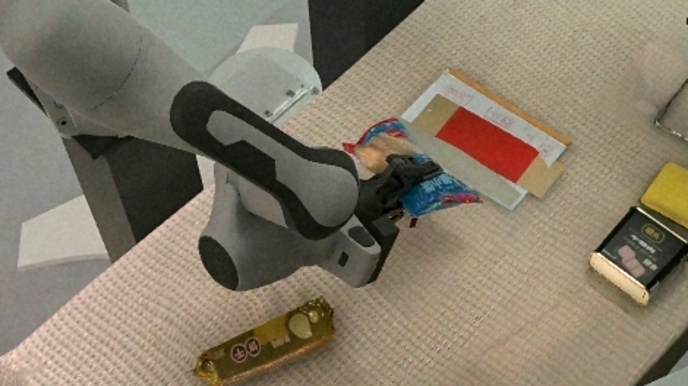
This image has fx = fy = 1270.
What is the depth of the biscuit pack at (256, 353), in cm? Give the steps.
Physical span: about 17.5 cm
Edge pixels: (205, 378), (333, 316)
Span in the image = sqrt((333 - 205)^2 + (378 - 316)^2) = 142 px
Distance = focal length * physical span / span in the image = 1270 * 17.5 / 142 = 156.5 cm
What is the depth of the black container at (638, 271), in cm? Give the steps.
Physical span: about 9.8 cm
Edge pixels: (614, 285), (665, 226)
Span in the image = sqrt((665 - 614)^2 + (285 - 226)^2) = 78 px
Distance = focal length * physical span / span in the image = 1270 * 9.8 / 78 = 159.6 cm
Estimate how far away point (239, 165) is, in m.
1.268
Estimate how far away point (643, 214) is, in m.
1.624
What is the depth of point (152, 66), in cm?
122.3
